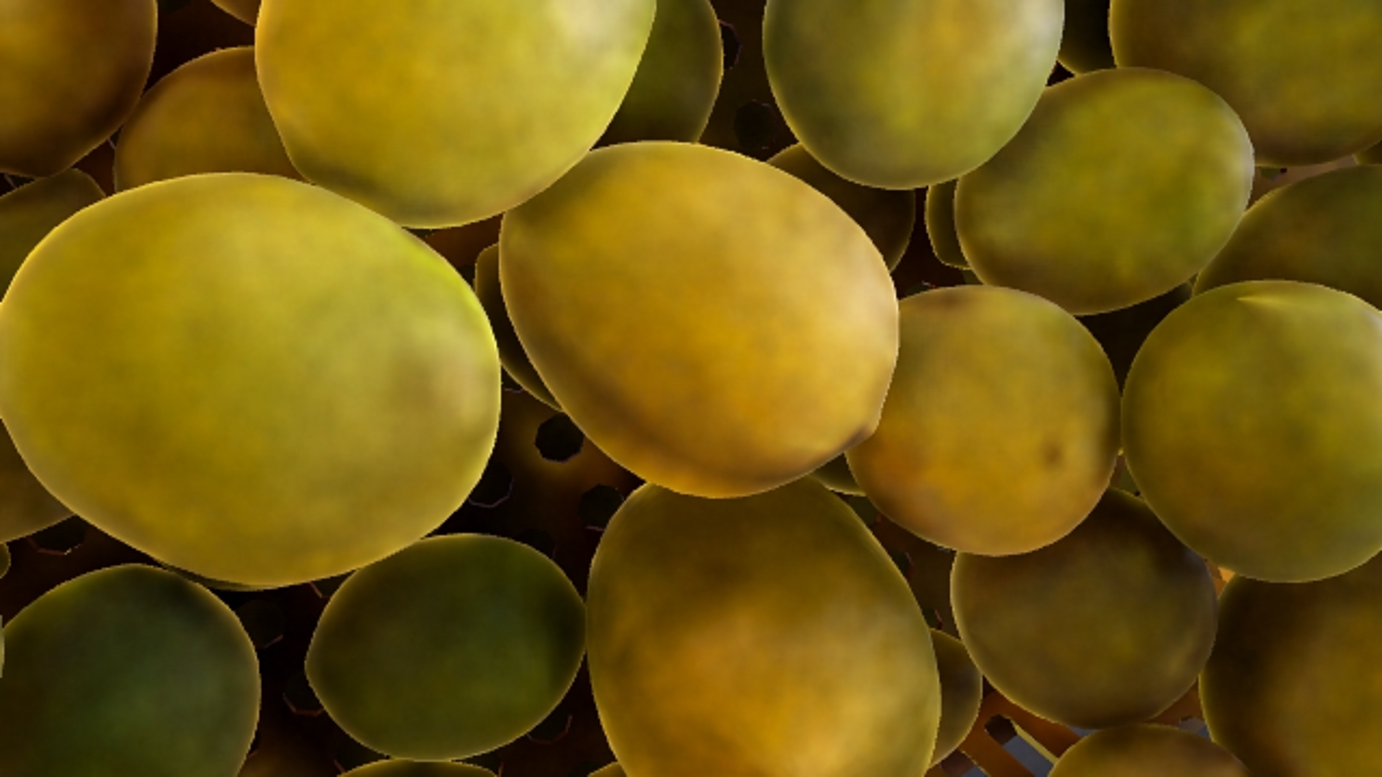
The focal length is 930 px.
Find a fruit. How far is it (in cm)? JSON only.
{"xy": [672, 270], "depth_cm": 12.6}
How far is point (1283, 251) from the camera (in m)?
0.166
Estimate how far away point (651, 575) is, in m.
0.168
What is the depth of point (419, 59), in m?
0.111
